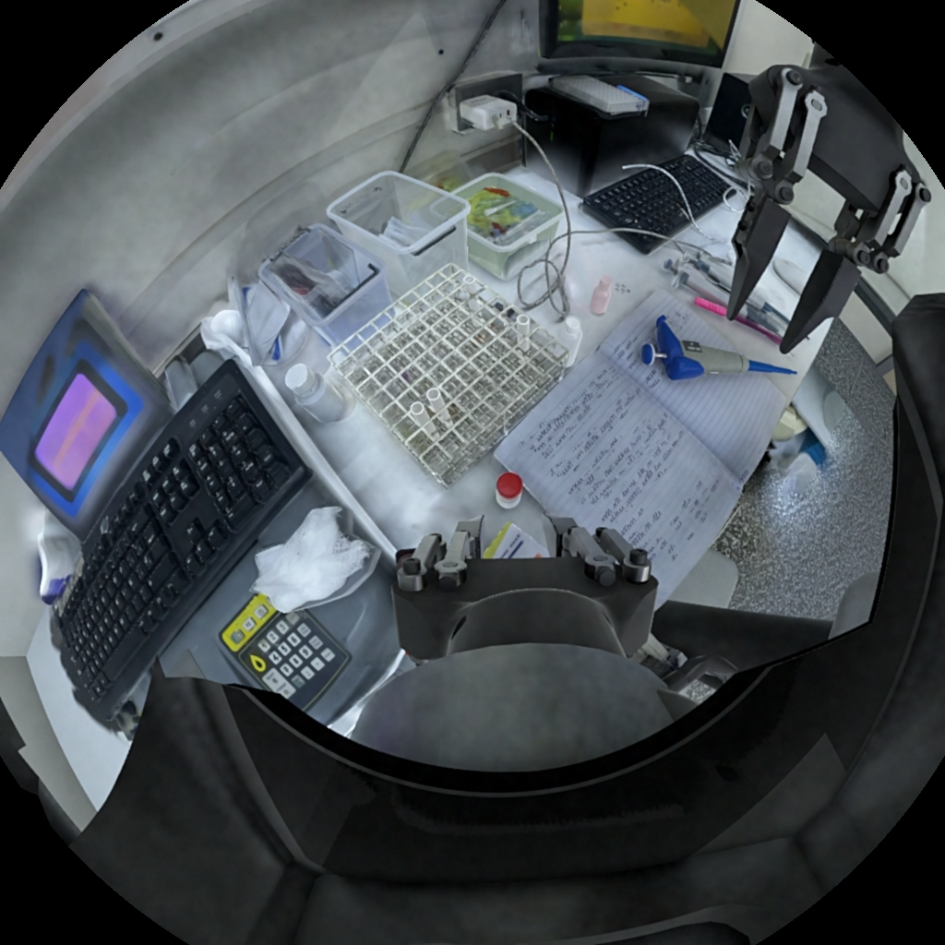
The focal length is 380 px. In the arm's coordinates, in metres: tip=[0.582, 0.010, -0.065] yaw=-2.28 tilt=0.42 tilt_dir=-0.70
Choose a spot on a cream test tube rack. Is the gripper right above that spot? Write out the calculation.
Cream test tube rack: pixel (486, 360)
Spot straight below the gripper: (511, 524)
Error right in the image: about -0.017 m
Error up in the image: about 0.189 m
Image right, in the arm's axes = (cos(yaw), sin(yaw)) = (cos(-2.28), sin(-2.28)) = (-0.651, -0.759)
Image up, in the arm's axes = (-sin(yaw), cos(yaw)) = (0.759, -0.651)
Move = error right * image right + error up * image up = -0.017 * (-0.651, -0.759) + 0.189 * (0.759, -0.651) = (0.155, -0.110) m
Target = tip + move = (0.582, 0.010) + (0.155, -0.110) = (0.737, -0.100) m
Length of the move = sqrt(0.155^2 + (-0.110)^2) = 0.190 m
Lined up (within 0.02 m)? 0.190 >= 0.02, so no
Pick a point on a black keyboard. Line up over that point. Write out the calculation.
Black keyboard: pixel (211, 523)
Spot straight below the gripper: (511, 524)
Error right in the image: about -0.252 m
Error up in the image: about -0.003 m
Image right, in the arm's axes = (cos(yaw), sin(yaw)) = (cos(-2.28), sin(-2.28)) = (-0.651, -0.759)
Image up, in the arm's axes = (-sin(yaw), cos(yaw)) = (0.759, -0.651)
Move = error right * image right + error up * image up = -0.252 * (-0.651, -0.759) + (-0.003) * (0.759, -0.651) = (0.162, 0.193) m
Target = tip + move = (0.582, 0.010) + (0.162, 0.193) = (0.744, 0.203) m
Length of the move = sqrt(0.162^2 + 0.193^2) = 0.252 m
Lined up already (within 0.02 m)? 0.252 >= 0.02, so no
